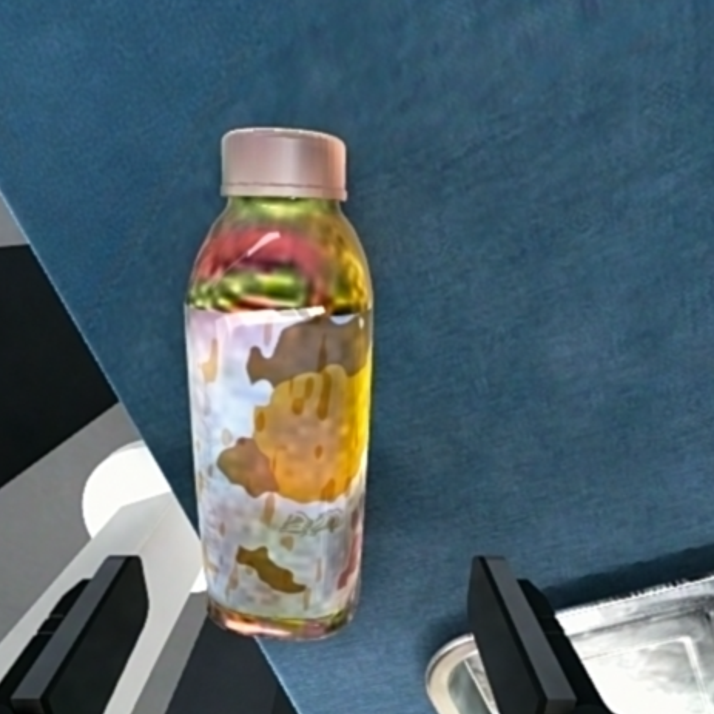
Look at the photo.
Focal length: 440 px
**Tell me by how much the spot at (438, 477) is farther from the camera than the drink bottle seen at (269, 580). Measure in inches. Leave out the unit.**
2.1

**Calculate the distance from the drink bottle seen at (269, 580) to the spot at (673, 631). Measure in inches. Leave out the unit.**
8.3

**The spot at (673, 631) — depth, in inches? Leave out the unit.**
8.6

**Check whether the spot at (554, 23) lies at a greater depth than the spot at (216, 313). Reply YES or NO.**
YES

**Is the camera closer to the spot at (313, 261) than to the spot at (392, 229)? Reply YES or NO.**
YES

